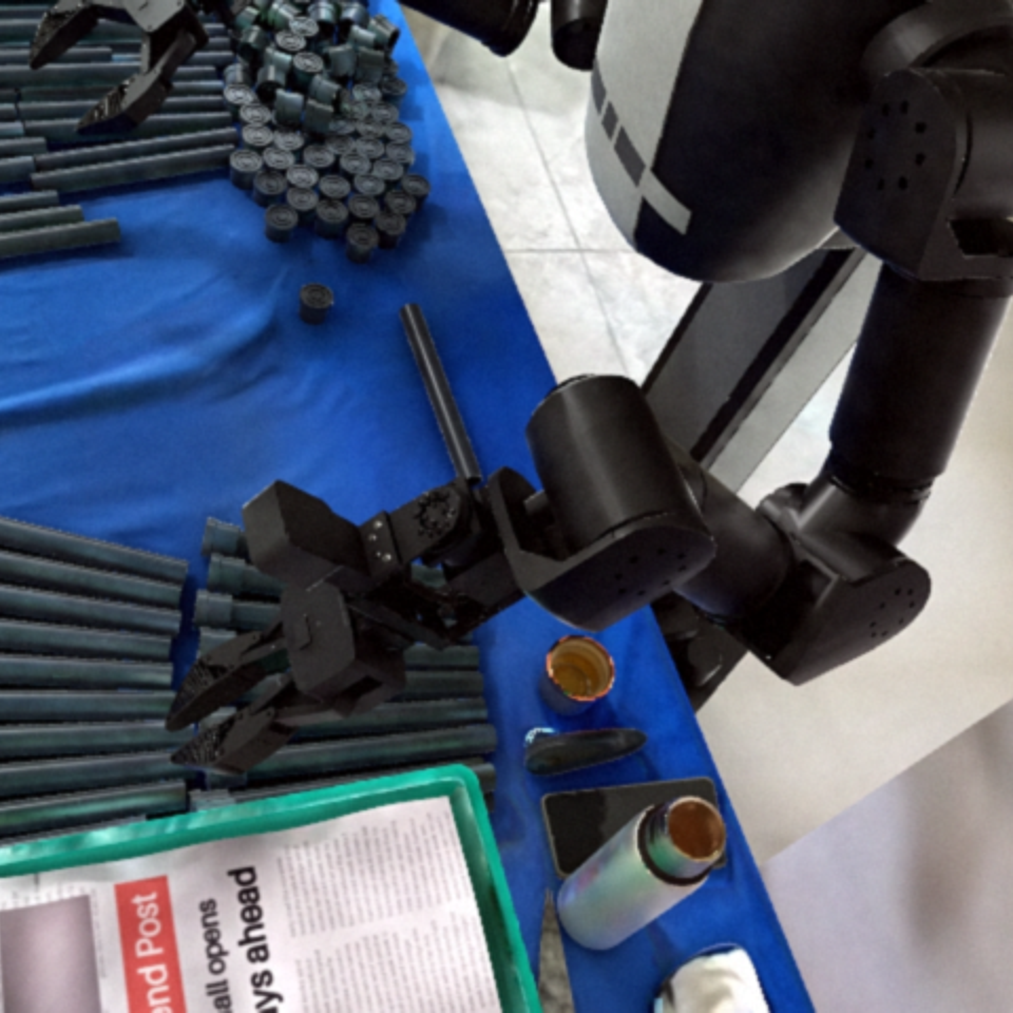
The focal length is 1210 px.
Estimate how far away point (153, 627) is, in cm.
103.2
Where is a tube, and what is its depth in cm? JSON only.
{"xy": [20, 775], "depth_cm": 93.2}
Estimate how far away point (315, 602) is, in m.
0.751
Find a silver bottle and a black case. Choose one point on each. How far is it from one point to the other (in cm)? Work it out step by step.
Silver bottle: at (693, 836), depth: about 89.3 cm
Black case: at (549, 756), depth: about 105.8 cm
Difference in the image plane: about 10.1 cm
Depth difference = 105.8 - 89.3 = 16.5 cm
Distance = sqrt(difference in the image plane^2 + depth difference^2) = sqrt(10.1^2 + 16.5^2) = 19.3 cm
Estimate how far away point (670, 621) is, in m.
1.674
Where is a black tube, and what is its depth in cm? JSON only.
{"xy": [440, 395], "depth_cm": 124.8}
